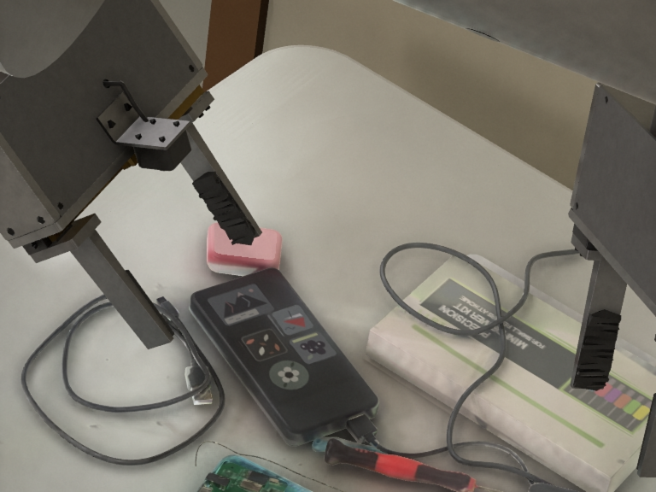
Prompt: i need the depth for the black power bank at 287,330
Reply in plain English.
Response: Relative to the camera, the black power bank at 287,330 sits at a depth of 1.63 m.

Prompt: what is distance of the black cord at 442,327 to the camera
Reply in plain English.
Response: The black cord at 442,327 is at a depth of 1.62 m.

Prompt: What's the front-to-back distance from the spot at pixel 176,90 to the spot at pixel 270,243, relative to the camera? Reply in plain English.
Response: From the camera, the spot at pixel 270,243 is more distant than the spot at pixel 176,90 by 0.27 m.

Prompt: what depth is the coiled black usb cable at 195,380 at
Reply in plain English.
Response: The coiled black usb cable at 195,380 has a depth from the camera of 1.59 m.

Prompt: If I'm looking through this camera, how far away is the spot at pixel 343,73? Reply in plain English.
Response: By my estimate, the spot at pixel 343,73 is 1.85 m from the camera.

